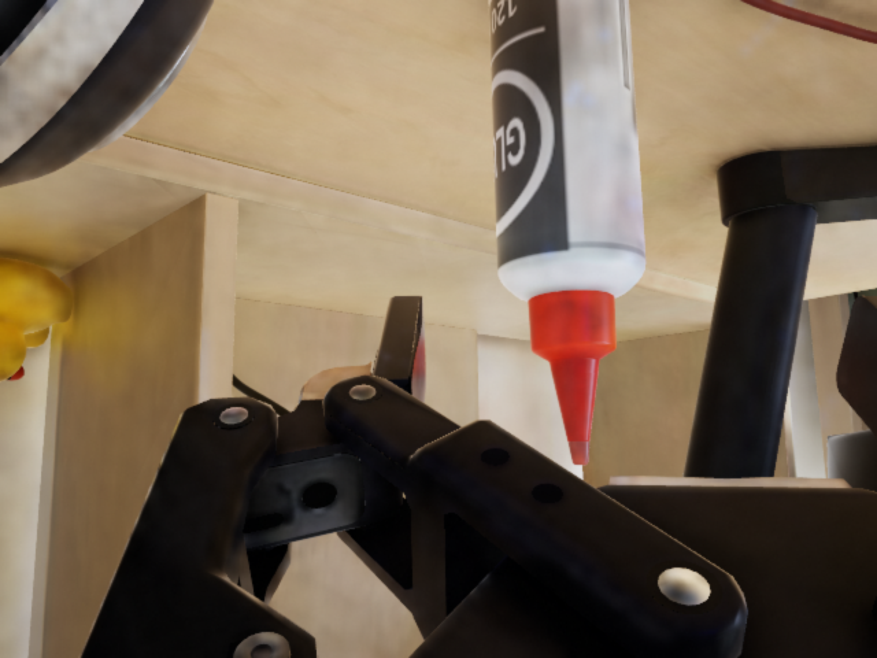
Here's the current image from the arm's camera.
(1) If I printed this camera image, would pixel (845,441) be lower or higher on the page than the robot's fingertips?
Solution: Lower.
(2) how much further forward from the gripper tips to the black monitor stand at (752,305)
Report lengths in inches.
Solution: 7.4 inches.
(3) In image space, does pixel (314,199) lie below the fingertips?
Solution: No.
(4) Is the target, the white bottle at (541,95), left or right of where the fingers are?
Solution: Left.
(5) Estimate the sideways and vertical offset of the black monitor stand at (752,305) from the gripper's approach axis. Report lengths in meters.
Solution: Right: 0.105 meters and down: 0.081 meters.
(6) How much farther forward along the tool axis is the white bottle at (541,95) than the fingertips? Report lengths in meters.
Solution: 0.060 meters.
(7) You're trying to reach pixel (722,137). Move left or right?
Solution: Right.
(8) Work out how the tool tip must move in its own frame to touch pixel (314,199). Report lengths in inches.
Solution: Left: 4.6 inches, down: 1.9 inches and forward: 9.6 inches.
